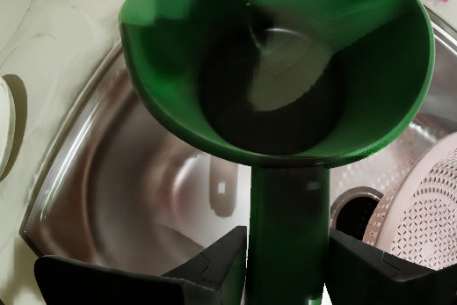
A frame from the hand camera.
Forward gap along the tool axis between gripper tips and the pink plastic colander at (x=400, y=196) (inches)? -> ~3.2 in.
Check whether the pink plastic colander lies right of the TCP. -> Yes.
